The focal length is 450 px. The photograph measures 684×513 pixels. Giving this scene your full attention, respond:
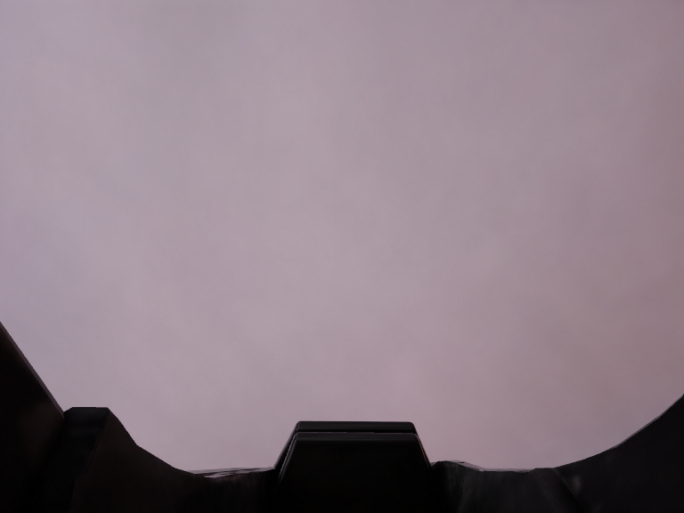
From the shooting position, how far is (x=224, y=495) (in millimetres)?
58

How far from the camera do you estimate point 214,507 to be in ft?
0.176

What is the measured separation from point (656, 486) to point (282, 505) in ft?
0.222

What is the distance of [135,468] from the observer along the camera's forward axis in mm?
34

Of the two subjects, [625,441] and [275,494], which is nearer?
[625,441]

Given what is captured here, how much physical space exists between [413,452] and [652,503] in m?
0.055

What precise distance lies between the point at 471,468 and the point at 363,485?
0.92 inches

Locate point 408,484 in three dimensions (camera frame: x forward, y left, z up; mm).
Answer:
(85, -13, -43)

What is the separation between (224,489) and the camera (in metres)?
0.058

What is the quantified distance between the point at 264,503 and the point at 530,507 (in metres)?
0.053

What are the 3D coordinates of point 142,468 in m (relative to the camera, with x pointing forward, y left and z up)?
(0.035, 0.016, -0.017)

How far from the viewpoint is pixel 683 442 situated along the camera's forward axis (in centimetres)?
3.1

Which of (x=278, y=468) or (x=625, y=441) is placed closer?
(x=625, y=441)

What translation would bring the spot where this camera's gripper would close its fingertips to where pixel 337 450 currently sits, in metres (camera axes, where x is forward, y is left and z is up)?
(-0.018, 0.004, 0.011)

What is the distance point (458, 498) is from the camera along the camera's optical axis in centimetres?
7.8

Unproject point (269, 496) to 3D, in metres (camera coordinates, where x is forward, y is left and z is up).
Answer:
(0.088, 0.014, -0.047)

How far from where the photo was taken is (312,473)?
85 millimetres

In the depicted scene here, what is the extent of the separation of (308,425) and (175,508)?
4.9 cm

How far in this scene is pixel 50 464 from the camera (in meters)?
0.028

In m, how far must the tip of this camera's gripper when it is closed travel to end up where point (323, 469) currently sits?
0.021

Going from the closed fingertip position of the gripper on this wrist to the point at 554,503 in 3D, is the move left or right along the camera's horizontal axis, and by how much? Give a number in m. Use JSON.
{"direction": "right", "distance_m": 0.018}

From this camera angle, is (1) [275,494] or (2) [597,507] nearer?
(2) [597,507]

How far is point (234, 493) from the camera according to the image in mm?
63
